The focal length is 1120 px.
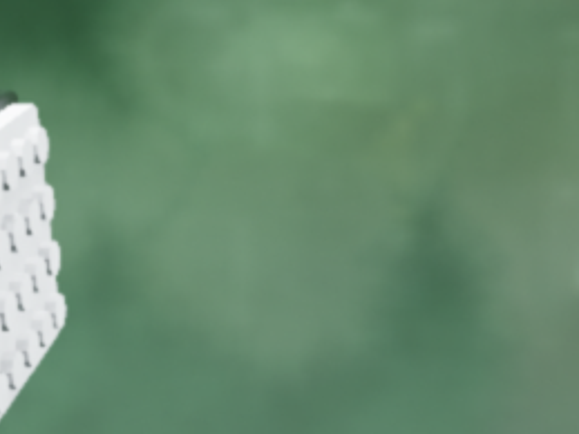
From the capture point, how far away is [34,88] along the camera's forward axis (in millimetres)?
980

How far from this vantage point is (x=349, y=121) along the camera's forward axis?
94.8cm

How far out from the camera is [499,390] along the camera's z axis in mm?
893

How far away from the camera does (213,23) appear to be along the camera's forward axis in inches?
38.42

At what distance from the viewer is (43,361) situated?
0.934 meters

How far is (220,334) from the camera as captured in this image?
3.030 ft

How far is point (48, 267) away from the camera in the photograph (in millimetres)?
99

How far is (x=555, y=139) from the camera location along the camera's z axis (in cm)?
92.8

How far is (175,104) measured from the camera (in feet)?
3.167
